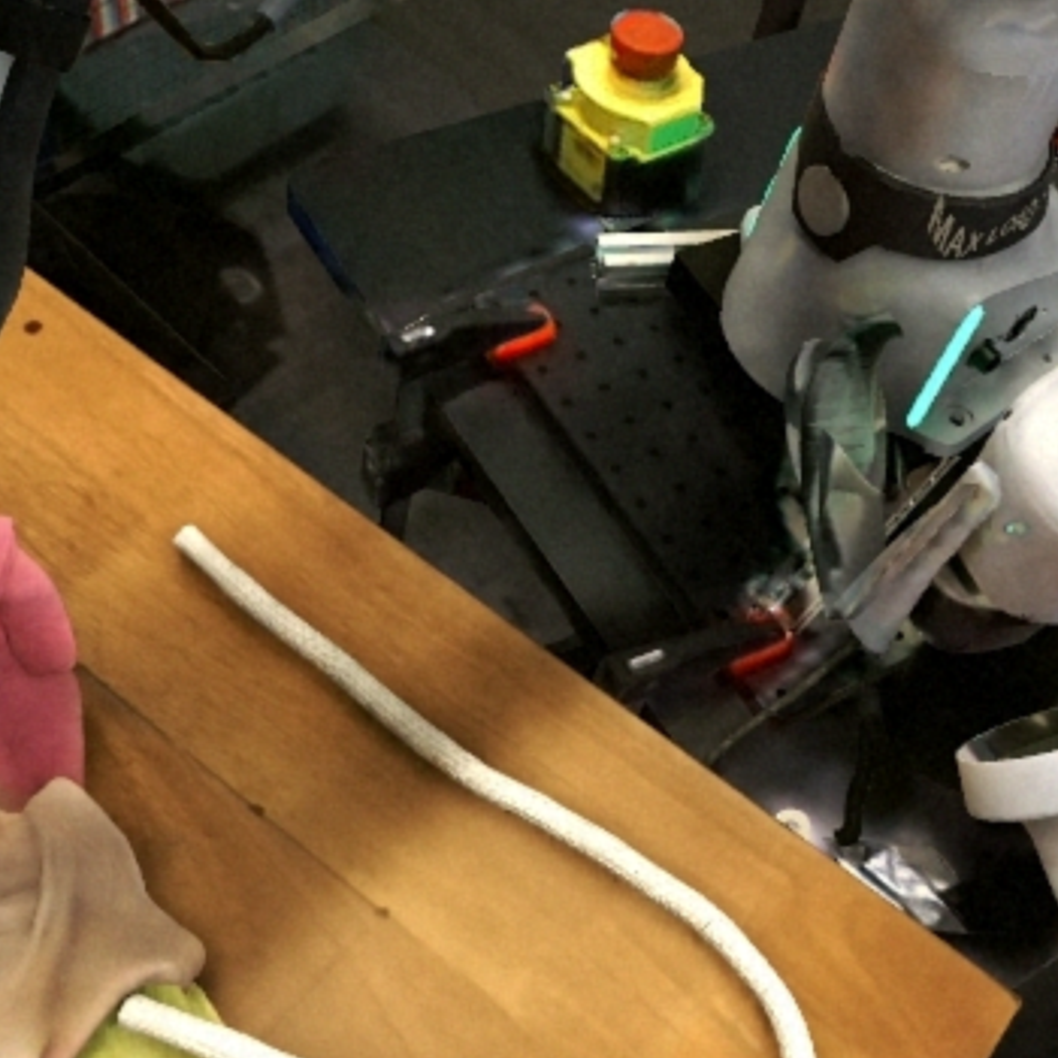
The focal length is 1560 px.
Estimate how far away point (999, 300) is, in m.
0.763
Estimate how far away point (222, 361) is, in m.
1.919
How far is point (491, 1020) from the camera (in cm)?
60.7
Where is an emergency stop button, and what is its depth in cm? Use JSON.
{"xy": [636, 92], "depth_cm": 91.4}
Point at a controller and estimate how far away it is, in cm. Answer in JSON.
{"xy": [1002, 769], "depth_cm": 62.9}
